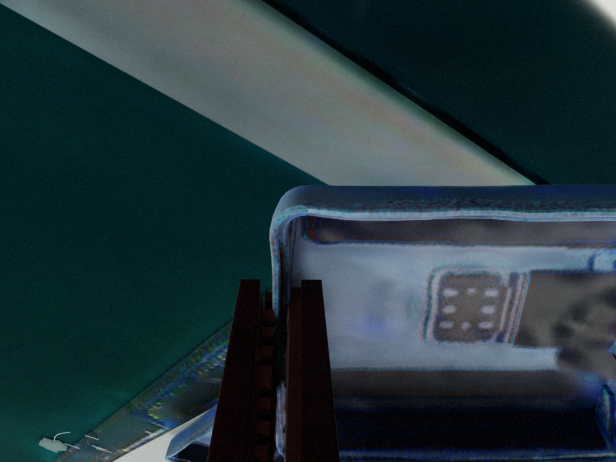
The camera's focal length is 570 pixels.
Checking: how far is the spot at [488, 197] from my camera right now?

Approx. 9.8 cm

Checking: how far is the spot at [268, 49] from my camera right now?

Approx. 14.9 cm

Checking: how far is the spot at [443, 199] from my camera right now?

Approx. 9.7 cm

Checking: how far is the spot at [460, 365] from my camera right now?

Approx. 13.0 cm

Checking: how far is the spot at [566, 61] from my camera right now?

Approx. 15.3 cm

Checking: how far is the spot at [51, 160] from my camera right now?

Approx. 18.6 cm

